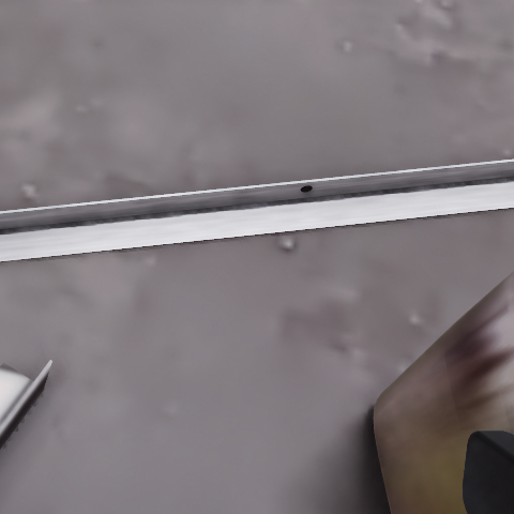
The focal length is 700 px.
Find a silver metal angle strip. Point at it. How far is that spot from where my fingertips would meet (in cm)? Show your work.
Where the fingertips would meet: at (130, 470), depth ≈ 9.2 cm
Silver metal angle strip: at (466, 197), depth ≈ 36.9 cm
Forward = object depth - fingertip depth = 36.9 - 9.2 = 27.7 cm
Right of the fingertips ≈ 16.2 cm
Down from the fingertips ≈ -5.9 cm
Straight-line distance = √(forward² + right² + down²) = √(27.7² + 16.2² + (-5.9)²) = 32.6 cm
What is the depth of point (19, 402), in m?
0.31
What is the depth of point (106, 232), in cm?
36.0
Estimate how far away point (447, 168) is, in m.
0.36
